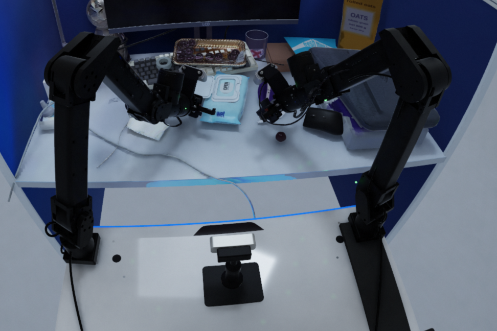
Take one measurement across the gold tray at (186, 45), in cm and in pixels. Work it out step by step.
Actual size ≈ 23.6 cm
Opposite edges: (173, 51), (245, 53)
Size in pixels = √((245 − 173)² + (53 − 51)²) = 72 px
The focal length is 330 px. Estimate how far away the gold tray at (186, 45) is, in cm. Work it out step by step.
Distance = focal length × actual size ÷ size in pixels = 330 × 23.6 ÷ 72 = 108.2 cm
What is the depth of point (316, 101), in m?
0.70
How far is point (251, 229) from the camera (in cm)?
67.3
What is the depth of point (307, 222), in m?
0.68
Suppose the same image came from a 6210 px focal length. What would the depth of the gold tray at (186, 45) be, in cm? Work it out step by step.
Distance = focal length × actual size ÷ size in pixels = 6210 × 23.6 ÷ 72 = 2035.5 cm
